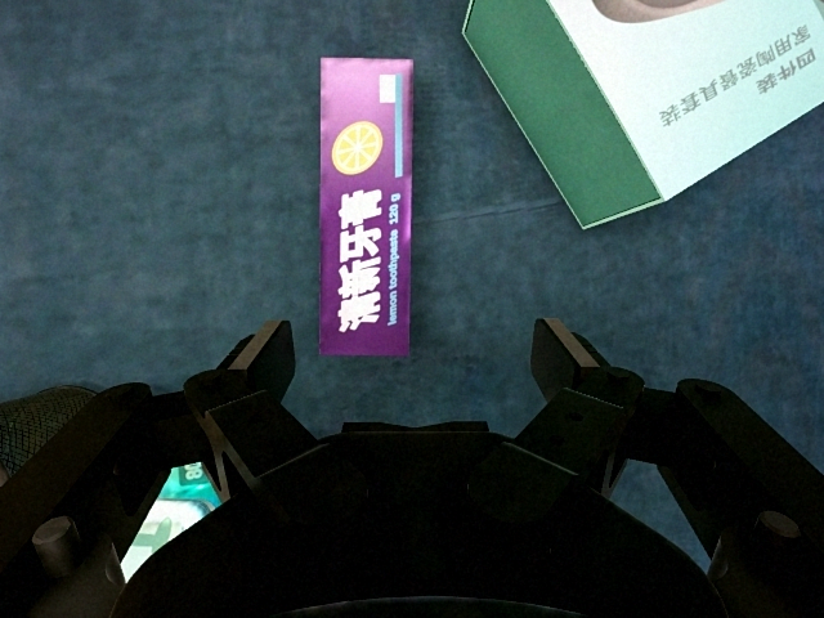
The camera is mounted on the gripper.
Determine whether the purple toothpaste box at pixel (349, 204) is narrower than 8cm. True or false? True
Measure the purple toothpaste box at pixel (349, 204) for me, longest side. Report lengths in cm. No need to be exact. Looks like 18cm.
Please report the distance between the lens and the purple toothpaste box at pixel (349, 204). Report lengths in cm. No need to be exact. The depth is 26cm.
